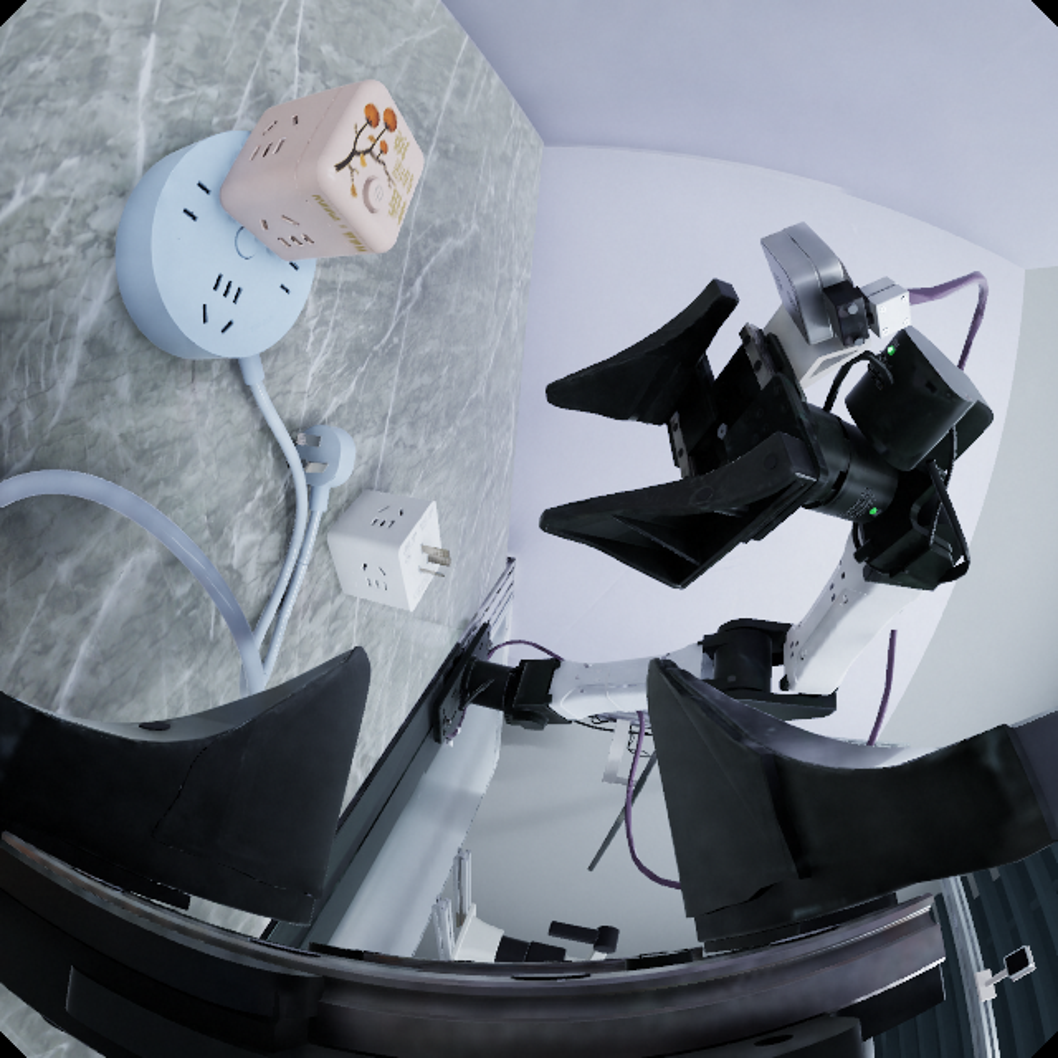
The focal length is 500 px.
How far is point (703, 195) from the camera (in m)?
0.620
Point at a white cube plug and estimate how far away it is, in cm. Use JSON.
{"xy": [392, 562], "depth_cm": 31.5}
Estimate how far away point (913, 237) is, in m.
0.545
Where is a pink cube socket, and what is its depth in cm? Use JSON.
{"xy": [326, 195], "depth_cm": 13.4}
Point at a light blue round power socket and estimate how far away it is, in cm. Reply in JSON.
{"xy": [166, 222], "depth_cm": 12.0}
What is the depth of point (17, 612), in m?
0.111
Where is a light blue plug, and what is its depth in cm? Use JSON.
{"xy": [329, 467], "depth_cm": 26.7}
